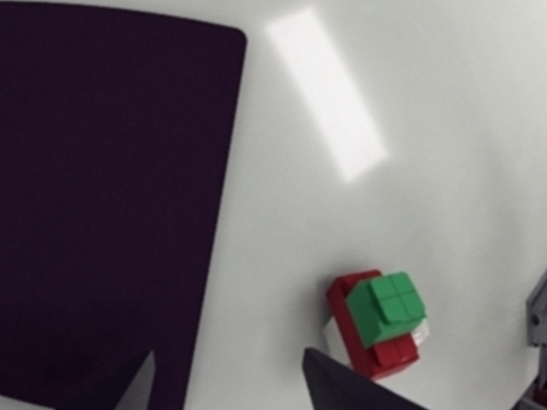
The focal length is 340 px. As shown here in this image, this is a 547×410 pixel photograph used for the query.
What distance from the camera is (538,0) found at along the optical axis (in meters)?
0.312

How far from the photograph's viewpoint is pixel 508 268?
0.286 metres

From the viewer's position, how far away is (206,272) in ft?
0.589

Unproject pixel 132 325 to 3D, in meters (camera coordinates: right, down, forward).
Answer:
(-0.075, 0.069, 0.168)

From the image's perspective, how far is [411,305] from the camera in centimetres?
16.1

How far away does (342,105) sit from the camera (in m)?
0.204

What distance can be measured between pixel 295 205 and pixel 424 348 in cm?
17.5

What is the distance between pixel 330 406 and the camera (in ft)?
0.284

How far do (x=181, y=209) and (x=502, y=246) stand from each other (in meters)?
0.294

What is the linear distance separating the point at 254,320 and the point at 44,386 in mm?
139

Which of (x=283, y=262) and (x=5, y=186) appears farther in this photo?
(x=283, y=262)

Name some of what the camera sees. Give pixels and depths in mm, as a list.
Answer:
- green toy brick (393,303): 160 mm
- red toy brick (375,357): 159 mm

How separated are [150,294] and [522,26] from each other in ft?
1.509

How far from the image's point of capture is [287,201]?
0.642 ft

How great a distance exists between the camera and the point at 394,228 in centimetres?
22.5

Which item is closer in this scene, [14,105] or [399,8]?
[14,105]

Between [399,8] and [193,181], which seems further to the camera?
[399,8]

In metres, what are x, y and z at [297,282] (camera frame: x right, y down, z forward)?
(0.015, 0.047, 0.202)
